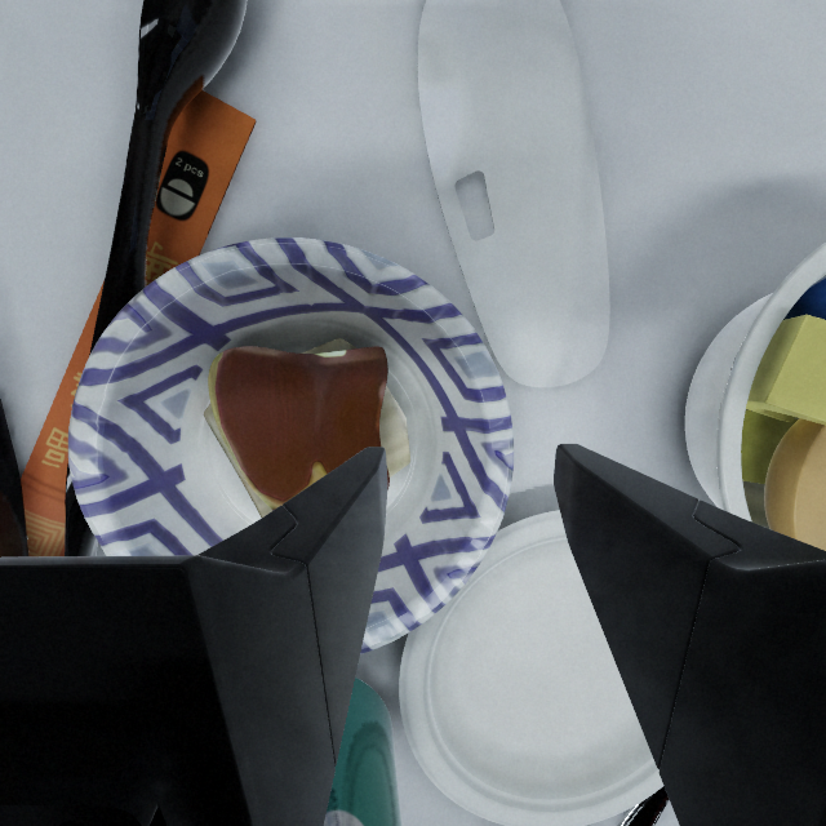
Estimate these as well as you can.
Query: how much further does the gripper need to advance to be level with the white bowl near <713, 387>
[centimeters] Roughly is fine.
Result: Looks like 9 cm.
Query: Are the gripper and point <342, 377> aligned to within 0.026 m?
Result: No
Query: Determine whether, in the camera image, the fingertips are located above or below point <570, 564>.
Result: In the camera image, the fingertips are above point <570, 564>.
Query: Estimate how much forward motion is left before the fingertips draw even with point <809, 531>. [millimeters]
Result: Something like 58 mm.
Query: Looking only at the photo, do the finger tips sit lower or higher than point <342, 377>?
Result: In the photo, the finger tips appear lower than point <342, 377>.
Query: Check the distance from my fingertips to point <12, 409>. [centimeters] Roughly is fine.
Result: Approximately 19 cm.
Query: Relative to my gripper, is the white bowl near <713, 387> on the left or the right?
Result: Right, judging by the image.
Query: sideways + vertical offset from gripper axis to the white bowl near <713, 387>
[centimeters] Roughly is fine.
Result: Shift 10 cm to the right and 1 cm down.
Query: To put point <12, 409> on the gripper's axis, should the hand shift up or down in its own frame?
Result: For pointing at point <12, 409>, the required vertical shift in the end effector's frame is down.
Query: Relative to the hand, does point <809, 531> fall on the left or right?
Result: right
